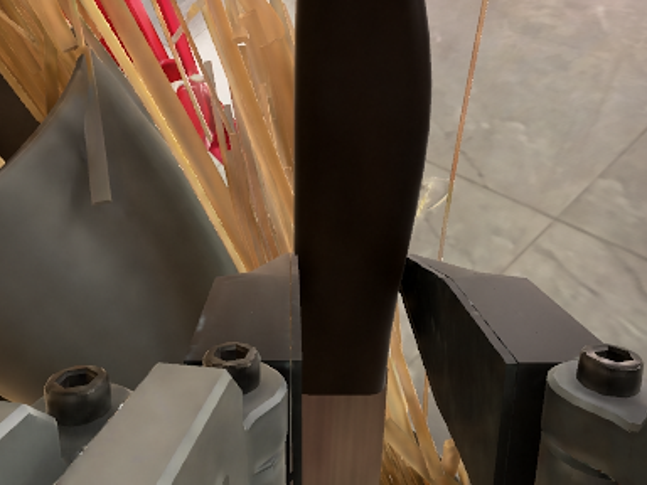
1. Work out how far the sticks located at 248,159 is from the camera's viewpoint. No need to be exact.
14cm
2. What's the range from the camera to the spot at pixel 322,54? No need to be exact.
9cm
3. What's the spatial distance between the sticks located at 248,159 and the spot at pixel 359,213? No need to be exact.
5cm
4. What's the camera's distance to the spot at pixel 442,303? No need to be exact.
9cm
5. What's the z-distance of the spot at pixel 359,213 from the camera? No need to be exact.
10cm
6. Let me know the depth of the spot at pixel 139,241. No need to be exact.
17cm
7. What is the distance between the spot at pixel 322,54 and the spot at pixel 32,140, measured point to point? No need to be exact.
9cm
